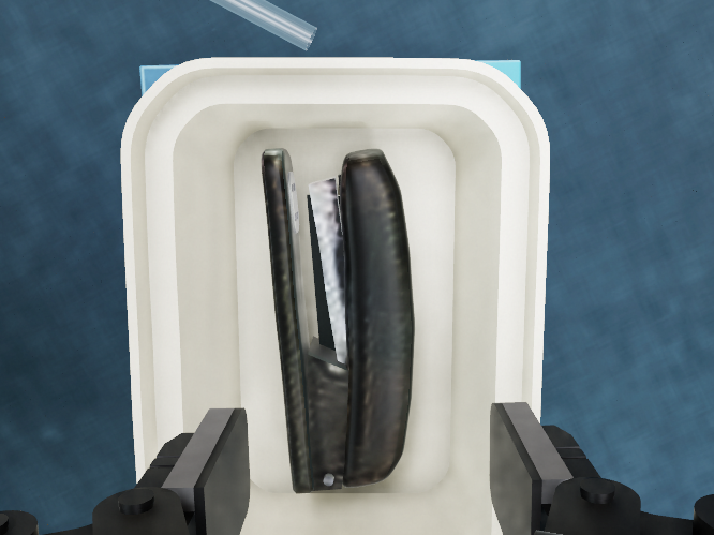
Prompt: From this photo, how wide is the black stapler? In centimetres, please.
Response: 4.7 cm

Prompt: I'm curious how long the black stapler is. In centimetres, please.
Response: 10.8 cm

